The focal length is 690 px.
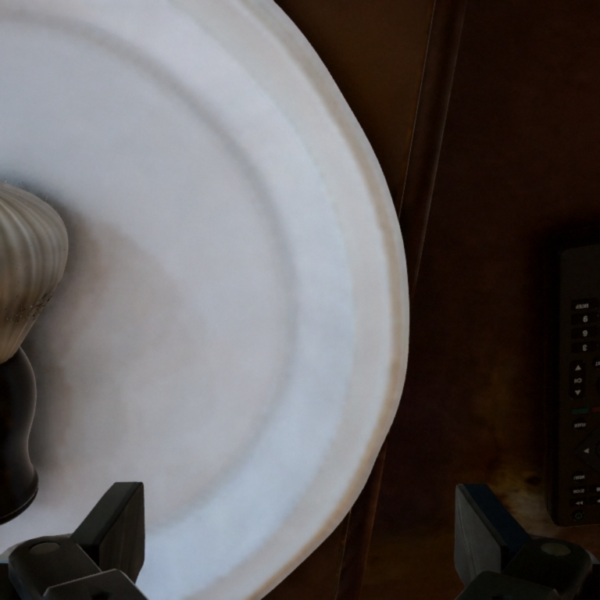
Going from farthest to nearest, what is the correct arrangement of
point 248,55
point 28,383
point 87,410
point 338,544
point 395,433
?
point 395,433 → point 338,544 → point 87,410 → point 28,383 → point 248,55

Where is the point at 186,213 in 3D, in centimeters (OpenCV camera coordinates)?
(-3.6, -2.7, 21.8)

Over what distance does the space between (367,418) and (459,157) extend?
0.551ft

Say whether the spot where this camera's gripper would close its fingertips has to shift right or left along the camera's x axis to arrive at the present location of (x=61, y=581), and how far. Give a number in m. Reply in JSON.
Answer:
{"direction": "left", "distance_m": 0.038}

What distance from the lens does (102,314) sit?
0.746ft

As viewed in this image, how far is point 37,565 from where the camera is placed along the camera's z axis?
0.115 m

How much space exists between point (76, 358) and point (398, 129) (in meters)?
0.130

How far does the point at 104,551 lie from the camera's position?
0.436 feet

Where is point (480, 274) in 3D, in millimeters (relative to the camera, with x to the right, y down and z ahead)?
(93, -13, 355)

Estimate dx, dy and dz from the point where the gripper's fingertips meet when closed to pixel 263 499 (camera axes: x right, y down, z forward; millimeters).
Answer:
(-13, 16, 62)

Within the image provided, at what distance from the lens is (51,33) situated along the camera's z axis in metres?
0.201

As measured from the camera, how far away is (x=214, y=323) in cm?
23.0

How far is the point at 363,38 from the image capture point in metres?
0.206

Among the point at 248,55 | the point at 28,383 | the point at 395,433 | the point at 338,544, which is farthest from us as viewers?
the point at 395,433

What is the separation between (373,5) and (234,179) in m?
0.066

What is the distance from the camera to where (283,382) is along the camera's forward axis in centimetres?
23.6

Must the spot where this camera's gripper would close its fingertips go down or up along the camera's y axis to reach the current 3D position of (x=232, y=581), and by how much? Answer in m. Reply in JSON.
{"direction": "down", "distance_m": 0.044}

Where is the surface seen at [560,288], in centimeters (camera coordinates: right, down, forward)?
(12.5, -0.5, 33.1)

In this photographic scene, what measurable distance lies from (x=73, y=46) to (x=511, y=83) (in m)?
0.209

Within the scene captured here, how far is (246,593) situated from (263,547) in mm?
19

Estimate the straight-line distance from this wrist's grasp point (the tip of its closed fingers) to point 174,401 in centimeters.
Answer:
7.7

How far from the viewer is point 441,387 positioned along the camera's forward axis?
37.5 cm

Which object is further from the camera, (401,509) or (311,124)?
(401,509)

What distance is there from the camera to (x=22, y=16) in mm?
199

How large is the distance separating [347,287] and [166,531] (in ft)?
0.384

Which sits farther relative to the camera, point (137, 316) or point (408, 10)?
point (137, 316)

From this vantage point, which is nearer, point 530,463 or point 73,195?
point 73,195
